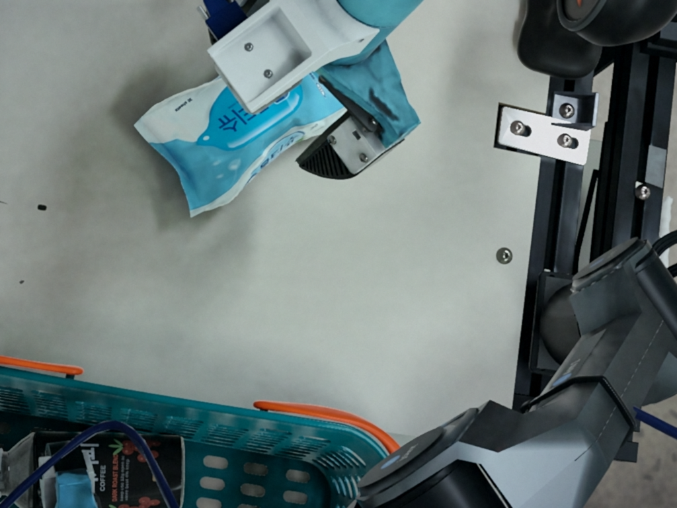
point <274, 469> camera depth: 106.0cm.
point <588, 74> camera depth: 99.3cm.
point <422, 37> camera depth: 98.3cm.
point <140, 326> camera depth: 91.6cm.
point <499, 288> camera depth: 96.6cm.
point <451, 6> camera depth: 99.1cm.
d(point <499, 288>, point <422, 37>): 20.8cm.
